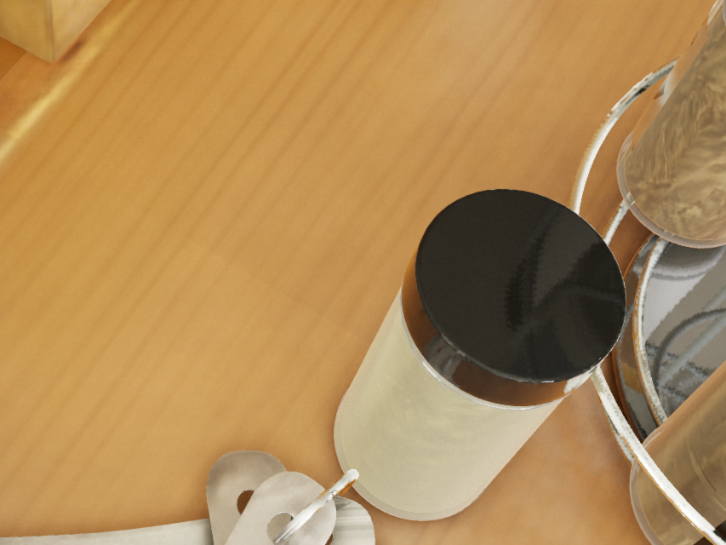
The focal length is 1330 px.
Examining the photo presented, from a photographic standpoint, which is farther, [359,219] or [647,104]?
[647,104]

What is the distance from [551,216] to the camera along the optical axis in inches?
11.04

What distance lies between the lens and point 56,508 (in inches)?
12.62

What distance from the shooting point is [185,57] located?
0.39 meters

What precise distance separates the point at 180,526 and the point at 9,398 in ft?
0.21

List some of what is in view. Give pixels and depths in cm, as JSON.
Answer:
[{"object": "large steel measuring cup", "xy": [238, 467], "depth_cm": 30.3}]

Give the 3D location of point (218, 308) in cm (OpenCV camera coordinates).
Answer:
(-3.9, 1.0, 35.6)

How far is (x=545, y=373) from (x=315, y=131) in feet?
0.49

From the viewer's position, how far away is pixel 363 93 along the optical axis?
401 mm

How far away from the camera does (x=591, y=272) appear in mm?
276

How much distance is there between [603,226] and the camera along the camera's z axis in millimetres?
397

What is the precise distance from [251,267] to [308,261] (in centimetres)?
1.6

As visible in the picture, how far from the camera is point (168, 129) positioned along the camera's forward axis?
380 mm

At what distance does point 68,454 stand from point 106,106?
106 millimetres

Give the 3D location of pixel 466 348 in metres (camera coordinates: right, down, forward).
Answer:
(0.020, 0.015, 0.261)

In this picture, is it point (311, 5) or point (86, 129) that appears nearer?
point (86, 129)

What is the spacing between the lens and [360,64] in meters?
0.41

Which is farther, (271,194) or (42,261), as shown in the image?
(271,194)
